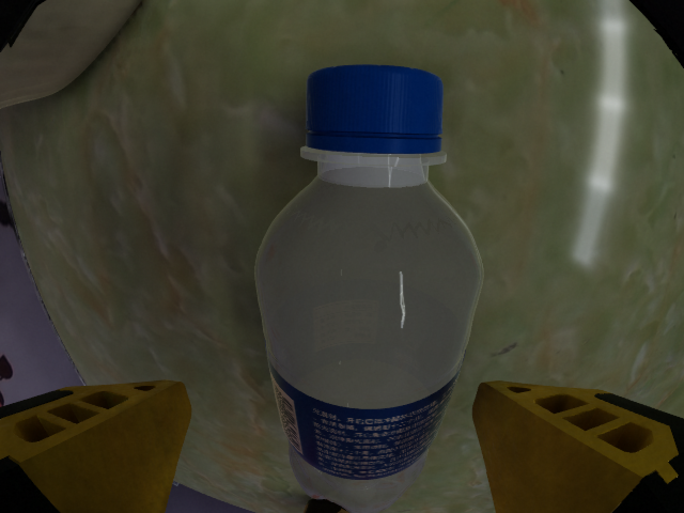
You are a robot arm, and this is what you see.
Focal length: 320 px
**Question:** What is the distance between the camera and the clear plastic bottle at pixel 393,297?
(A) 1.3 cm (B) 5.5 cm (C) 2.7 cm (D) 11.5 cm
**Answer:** B

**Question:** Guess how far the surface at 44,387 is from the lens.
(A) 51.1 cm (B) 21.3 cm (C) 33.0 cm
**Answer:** B

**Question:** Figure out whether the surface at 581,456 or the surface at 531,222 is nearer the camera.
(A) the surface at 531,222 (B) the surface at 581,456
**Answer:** B

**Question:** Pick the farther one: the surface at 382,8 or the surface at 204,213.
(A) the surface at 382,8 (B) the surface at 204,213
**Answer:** B

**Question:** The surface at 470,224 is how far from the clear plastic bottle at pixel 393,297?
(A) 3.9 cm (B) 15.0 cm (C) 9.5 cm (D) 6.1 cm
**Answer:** D

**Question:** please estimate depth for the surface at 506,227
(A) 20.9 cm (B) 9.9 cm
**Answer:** B

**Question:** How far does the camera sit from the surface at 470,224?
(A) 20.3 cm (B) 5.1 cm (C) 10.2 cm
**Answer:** C

